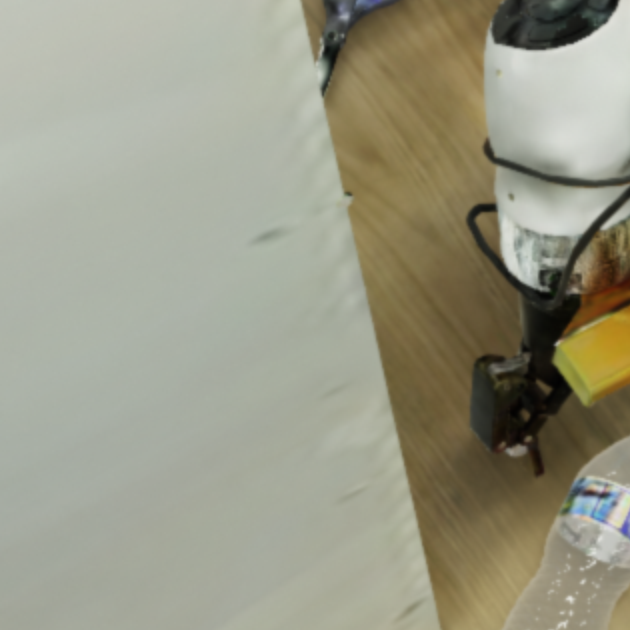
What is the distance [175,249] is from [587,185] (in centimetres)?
32.5

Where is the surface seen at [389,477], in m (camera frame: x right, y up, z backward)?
(0.040, -0.089, -1.231)

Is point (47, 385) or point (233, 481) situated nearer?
point (47, 385)

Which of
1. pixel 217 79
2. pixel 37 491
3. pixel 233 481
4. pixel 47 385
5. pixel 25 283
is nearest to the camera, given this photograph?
pixel 217 79

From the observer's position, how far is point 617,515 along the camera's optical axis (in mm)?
1461

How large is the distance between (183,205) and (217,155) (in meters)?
0.030

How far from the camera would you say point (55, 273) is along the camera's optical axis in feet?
2.990

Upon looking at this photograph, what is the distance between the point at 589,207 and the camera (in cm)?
125.9

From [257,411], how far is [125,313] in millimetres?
150

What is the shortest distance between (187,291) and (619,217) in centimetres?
37.8

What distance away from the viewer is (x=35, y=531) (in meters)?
1.093

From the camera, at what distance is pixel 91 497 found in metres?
1.090

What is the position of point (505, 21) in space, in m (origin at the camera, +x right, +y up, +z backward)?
(0.102, 0.158, -1.218)

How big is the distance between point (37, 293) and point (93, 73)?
13.4cm

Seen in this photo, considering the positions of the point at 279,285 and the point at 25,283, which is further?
the point at 279,285

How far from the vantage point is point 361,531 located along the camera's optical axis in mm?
1277

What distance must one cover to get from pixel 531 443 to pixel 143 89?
0.621 meters

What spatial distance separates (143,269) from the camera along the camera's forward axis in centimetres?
93.9

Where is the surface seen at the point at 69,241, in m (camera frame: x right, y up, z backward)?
(-0.097, 0.029, -0.897)

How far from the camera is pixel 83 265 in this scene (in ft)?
3.005

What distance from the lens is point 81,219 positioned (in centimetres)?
88.8

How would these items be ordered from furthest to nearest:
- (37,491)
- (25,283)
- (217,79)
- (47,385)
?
(37,491) > (47,385) > (25,283) > (217,79)

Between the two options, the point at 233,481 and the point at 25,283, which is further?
the point at 233,481
